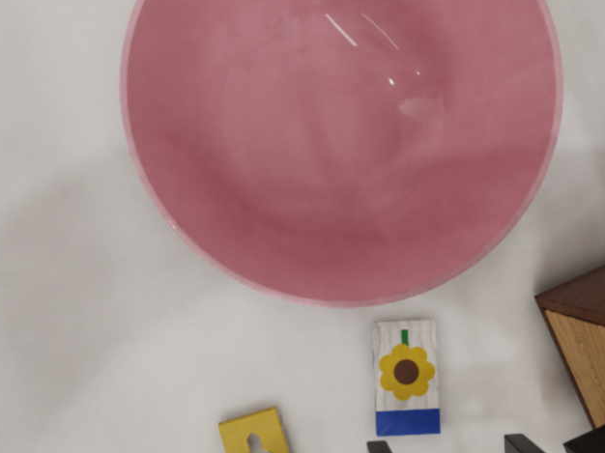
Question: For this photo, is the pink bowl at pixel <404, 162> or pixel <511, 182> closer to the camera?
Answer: Pixel <511, 182>

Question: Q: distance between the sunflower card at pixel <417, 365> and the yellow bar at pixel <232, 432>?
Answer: 92 mm

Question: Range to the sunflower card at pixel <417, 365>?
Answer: 244 mm

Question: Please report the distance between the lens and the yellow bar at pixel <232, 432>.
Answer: 240 mm

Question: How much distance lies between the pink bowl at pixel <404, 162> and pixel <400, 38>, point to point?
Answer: 55 mm

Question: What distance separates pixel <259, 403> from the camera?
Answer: 245 mm

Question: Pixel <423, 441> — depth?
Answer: 247 mm

